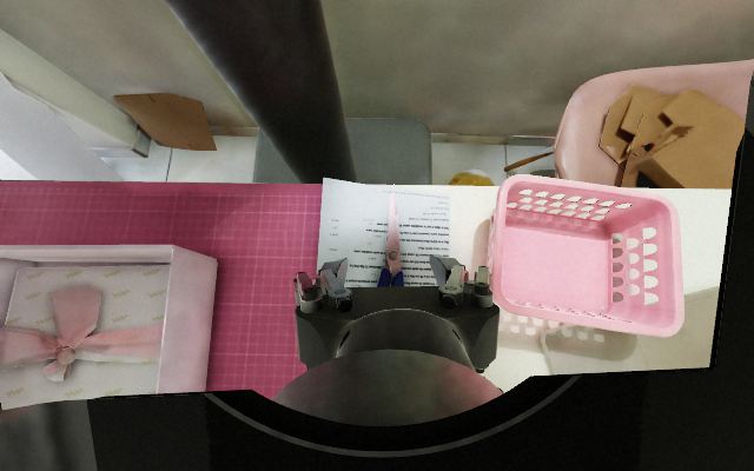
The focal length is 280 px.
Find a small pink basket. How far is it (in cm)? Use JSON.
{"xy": [541, 249], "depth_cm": 30.4}
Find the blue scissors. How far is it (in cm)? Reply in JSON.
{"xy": [395, 247], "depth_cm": 29.7}
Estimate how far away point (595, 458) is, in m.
0.014
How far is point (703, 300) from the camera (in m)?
0.284
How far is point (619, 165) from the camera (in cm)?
63.7
